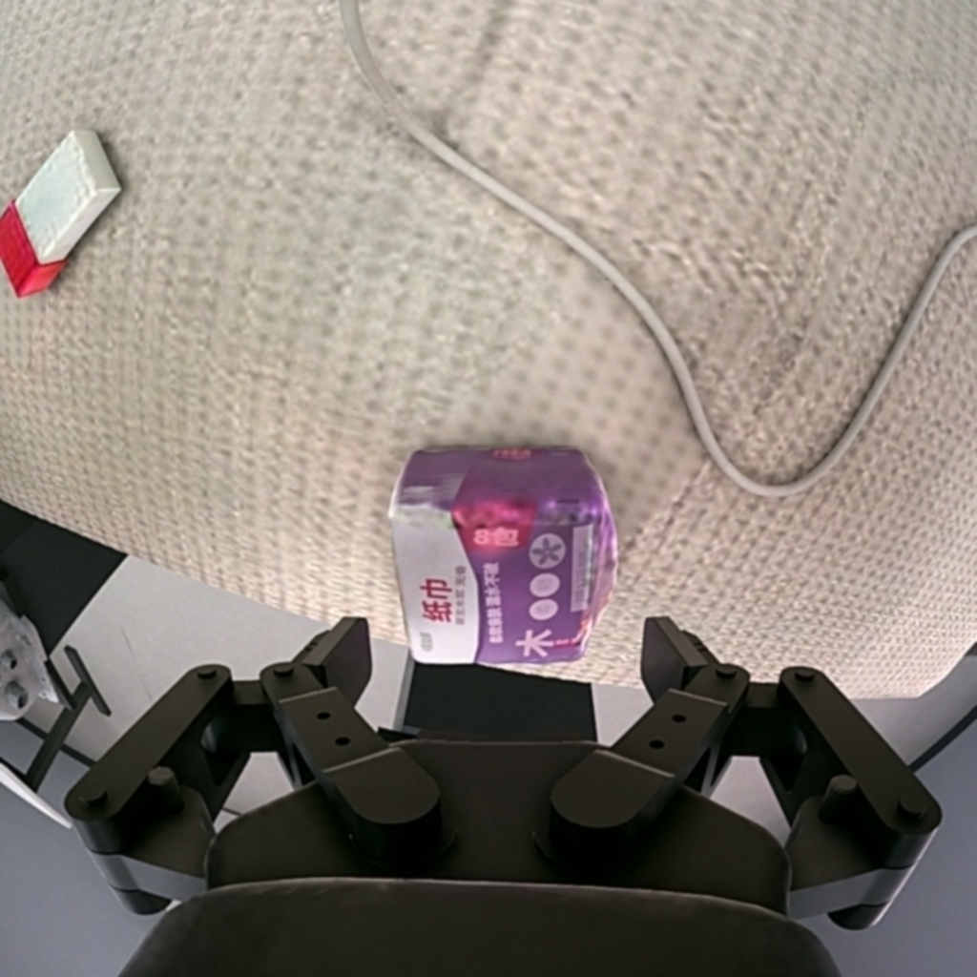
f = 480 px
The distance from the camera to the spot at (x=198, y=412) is seven inches.
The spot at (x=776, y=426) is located five inches from the end effector's fingertips.
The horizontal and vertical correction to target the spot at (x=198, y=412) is five inches to the left and three inches up.
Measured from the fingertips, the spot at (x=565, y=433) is three inches away.
